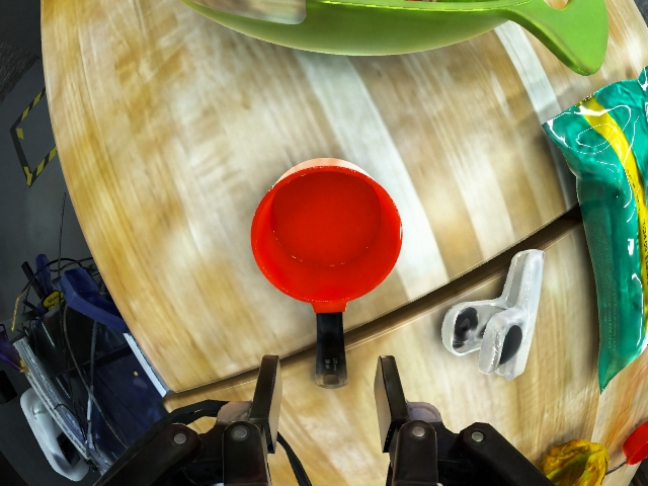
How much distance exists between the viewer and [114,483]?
4.7 centimetres

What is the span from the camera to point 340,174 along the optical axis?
138 millimetres

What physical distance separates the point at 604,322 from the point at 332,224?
0.743ft

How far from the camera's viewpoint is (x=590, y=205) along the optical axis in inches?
5.21

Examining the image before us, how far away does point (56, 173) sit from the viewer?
42.40 inches

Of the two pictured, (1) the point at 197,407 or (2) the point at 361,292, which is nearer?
(1) the point at 197,407

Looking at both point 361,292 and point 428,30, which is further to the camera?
point 361,292

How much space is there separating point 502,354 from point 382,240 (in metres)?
0.086

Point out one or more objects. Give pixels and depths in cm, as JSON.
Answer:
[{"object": "red measuring cup", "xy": [319, 222], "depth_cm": 14.7}, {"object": "white clip", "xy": [508, 345], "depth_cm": 12.4}]

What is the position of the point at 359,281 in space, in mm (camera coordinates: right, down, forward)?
(17, 18, 137)

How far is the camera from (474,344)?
0.159 meters

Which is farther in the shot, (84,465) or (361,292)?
(84,465)

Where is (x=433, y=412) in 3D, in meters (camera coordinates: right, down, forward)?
(0.038, 0.059, 0.087)

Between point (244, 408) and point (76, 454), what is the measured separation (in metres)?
0.537

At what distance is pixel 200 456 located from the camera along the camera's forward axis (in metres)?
0.068

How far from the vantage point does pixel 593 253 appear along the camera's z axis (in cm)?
14.6

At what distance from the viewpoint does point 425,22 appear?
6.4 centimetres

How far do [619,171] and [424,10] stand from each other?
154 millimetres
